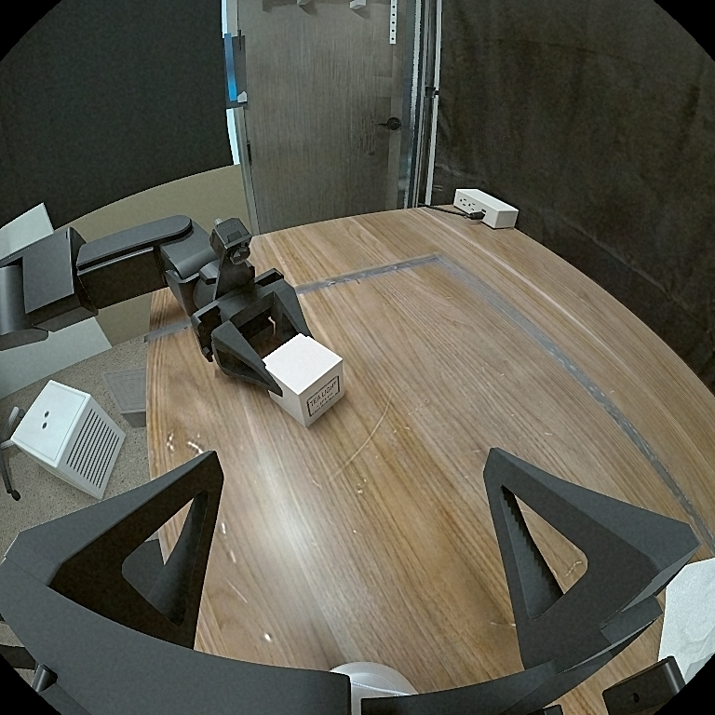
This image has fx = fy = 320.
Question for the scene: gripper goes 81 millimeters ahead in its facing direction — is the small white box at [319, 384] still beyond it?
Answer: yes
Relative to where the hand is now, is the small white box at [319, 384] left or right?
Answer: That's left.
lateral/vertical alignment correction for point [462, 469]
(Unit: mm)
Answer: That's 93 millimeters to the right and 111 millimeters down.
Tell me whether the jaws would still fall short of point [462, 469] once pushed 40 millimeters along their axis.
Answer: yes
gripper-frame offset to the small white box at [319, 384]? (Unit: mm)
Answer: Measured from the fingertips in the gripper's own frame, the small white box at [319, 384] lies 27 millimeters to the left, 48 millimeters down and 147 millimeters forward.
